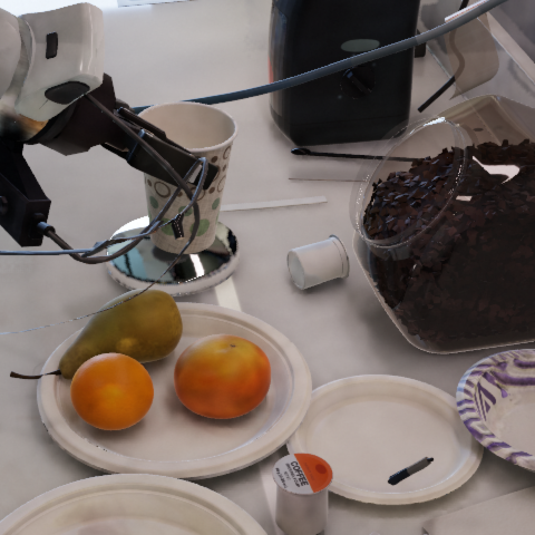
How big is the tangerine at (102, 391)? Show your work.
Physical span ≈ 6.5 cm
Opposite edges: (70, 391), (153, 391)
Span in pixels = 153 - 70 = 83 px
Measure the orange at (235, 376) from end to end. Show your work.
Physical span ≈ 7.7 cm
Opposite edges: (173, 376), (270, 376)
Span in pixels = 270 - 173 = 97 px
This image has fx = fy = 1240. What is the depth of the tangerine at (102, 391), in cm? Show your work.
Depth = focal length * physical span / span in pixels = 1240 * 6.5 / 83 = 97.1 cm
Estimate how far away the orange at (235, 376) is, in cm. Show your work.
Depth = focal length * physical span / span in pixels = 1240 * 7.7 / 97 = 98.4 cm
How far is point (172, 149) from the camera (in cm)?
96.5
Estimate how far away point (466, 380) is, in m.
0.973
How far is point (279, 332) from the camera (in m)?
1.059
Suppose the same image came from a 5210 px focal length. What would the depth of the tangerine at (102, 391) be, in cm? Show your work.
Depth = focal length * physical span / span in pixels = 5210 * 6.5 / 83 = 408.0 cm
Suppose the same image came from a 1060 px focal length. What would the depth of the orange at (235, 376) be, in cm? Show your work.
Depth = focal length * physical span / span in pixels = 1060 * 7.7 / 97 = 84.1 cm
